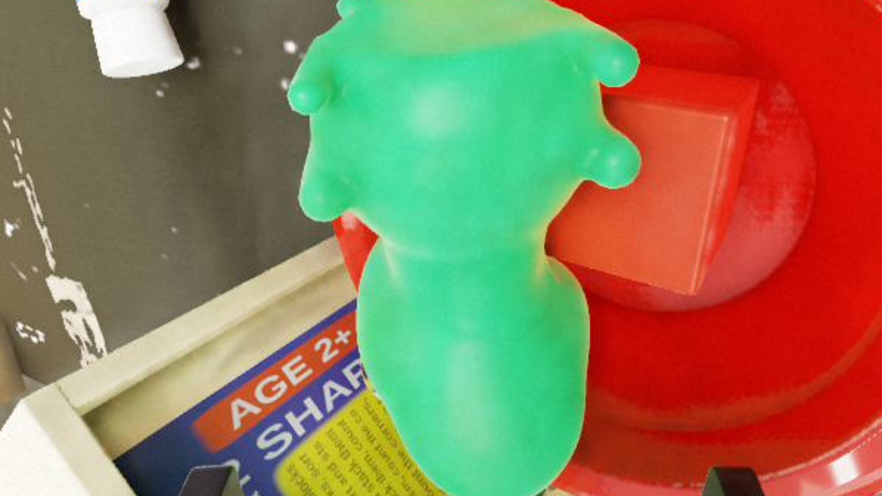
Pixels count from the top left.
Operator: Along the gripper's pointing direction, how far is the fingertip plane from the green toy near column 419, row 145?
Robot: About 0.015 meters, forward only.
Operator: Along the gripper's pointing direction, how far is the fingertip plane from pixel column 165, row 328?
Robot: About 0.047 meters, forward only.
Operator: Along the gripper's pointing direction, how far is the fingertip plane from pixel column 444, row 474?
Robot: About 0.012 meters, forward only.
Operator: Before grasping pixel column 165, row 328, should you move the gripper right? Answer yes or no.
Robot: no
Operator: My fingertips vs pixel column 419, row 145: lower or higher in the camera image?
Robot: In the camera image, the fingertips appear lower than pixel column 419, row 145.
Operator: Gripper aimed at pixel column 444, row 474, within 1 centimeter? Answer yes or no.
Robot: no
